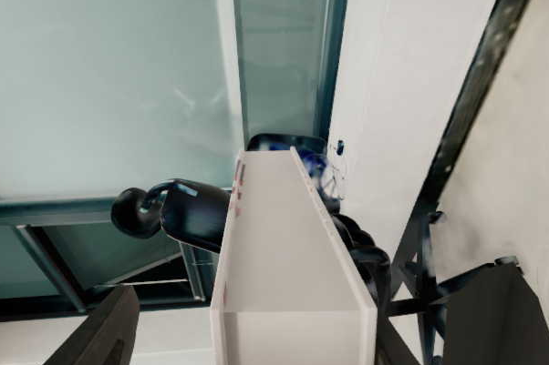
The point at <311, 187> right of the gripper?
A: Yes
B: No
A: Yes

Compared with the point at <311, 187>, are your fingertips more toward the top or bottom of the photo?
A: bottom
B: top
A: bottom

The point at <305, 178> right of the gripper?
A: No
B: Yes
B: Yes

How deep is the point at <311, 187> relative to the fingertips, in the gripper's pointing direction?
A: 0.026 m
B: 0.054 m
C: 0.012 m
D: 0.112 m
B: 0.054 m

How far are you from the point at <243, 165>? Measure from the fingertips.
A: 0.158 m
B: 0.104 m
B: 0.104 m

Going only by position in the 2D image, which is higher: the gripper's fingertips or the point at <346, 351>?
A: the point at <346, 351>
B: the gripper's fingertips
B: the gripper's fingertips

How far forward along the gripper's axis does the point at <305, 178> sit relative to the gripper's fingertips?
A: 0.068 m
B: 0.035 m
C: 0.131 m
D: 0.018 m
A: 0.068 m

